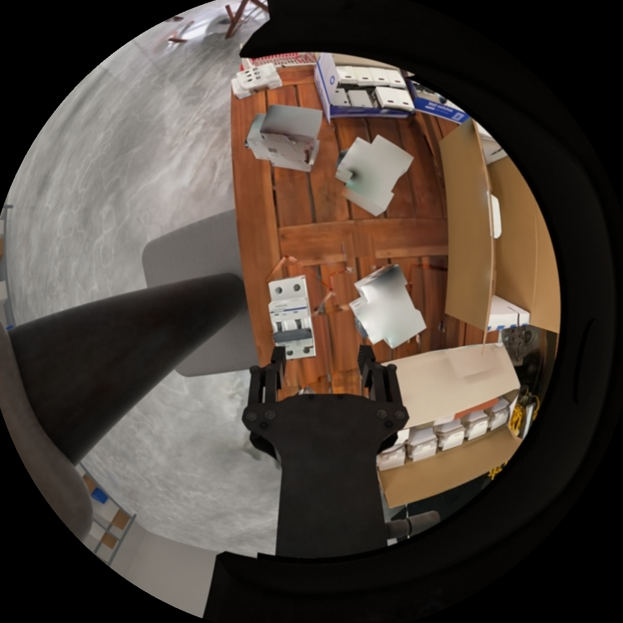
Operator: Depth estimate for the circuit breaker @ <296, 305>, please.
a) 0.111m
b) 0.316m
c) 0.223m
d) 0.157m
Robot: c)
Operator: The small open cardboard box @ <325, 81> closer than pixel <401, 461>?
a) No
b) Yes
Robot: b)
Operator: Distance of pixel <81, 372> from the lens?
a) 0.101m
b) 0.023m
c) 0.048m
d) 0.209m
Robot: a)
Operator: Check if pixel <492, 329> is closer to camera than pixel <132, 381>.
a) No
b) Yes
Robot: a)
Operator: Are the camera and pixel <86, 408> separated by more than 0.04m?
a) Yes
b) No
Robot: a)
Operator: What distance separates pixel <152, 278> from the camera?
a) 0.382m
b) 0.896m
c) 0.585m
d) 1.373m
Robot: c)
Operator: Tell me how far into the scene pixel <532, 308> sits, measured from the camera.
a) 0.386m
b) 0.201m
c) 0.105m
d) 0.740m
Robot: b)
